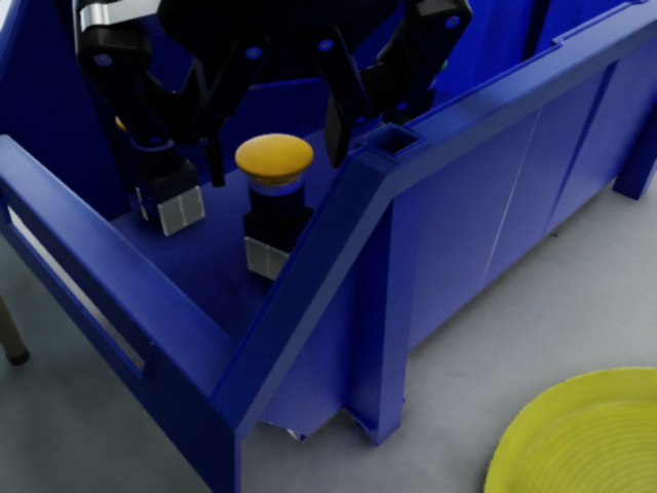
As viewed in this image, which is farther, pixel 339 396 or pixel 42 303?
pixel 42 303

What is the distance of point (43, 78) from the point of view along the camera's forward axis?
30.7cm

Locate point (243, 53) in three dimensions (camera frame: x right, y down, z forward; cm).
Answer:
(-2.9, -6.6, 19.4)

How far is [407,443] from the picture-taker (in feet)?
0.89

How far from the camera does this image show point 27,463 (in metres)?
1.04

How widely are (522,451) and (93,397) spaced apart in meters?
1.07

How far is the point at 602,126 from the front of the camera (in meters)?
0.32

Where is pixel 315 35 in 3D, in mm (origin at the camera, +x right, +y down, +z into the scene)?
(-4, -72, 195)

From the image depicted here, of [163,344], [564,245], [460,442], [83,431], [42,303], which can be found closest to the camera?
[163,344]

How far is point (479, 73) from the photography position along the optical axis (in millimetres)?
477

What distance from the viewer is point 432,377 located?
30.1cm

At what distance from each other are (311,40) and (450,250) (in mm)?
111

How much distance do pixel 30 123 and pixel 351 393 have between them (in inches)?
8.90

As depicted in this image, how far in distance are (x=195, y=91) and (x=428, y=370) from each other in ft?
0.60

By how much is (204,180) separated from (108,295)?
0.20m

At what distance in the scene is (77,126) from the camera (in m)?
0.33

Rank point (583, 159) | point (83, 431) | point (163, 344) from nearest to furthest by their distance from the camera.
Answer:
point (163, 344) < point (583, 159) < point (83, 431)

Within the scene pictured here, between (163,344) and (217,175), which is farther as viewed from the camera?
(217,175)

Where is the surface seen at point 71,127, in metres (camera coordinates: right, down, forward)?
(-0.149, -0.068, 0.329)

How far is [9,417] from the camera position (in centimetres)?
111.1

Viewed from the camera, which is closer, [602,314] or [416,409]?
[416,409]

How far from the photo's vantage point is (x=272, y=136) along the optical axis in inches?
11.85

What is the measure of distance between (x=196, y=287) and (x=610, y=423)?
0.746ft
